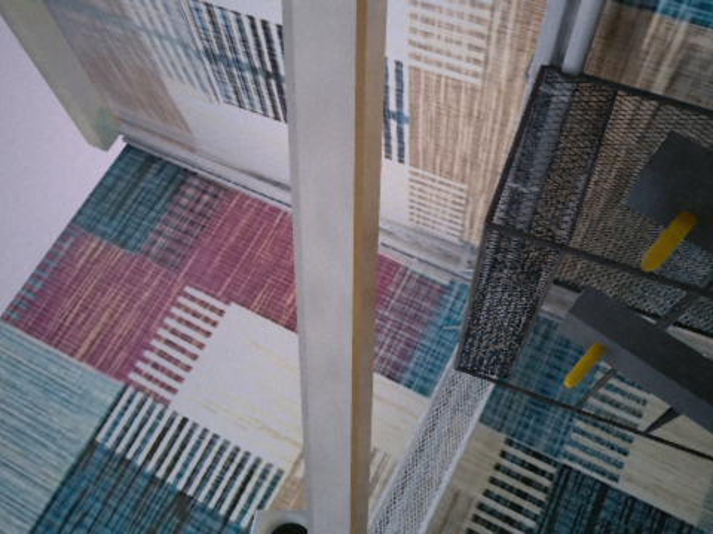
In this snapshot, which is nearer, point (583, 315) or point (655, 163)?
point (655, 163)

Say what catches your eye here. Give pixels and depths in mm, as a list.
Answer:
- flat panel [342,295]: 46 mm

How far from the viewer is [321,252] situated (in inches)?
1.75

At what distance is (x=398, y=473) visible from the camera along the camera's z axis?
2.301 ft

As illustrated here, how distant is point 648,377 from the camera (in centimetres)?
26.7

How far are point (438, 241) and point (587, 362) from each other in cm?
60.5

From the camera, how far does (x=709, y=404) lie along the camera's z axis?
0.254 m

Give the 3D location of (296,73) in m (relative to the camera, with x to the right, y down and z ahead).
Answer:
(-0.003, -0.010, 0.037)

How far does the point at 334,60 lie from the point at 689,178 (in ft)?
0.572

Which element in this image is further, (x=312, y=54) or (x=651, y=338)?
(x=651, y=338)

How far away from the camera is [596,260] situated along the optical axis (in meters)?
0.425

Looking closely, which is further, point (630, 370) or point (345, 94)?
point (630, 370)

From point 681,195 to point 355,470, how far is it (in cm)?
16.0

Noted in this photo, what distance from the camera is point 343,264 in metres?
0.045

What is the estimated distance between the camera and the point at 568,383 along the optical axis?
267 millimetres

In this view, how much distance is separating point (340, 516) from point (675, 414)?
619 millimetres

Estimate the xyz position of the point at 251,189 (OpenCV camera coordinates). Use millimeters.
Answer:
(-128, -95, 926)

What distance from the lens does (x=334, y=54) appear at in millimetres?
37
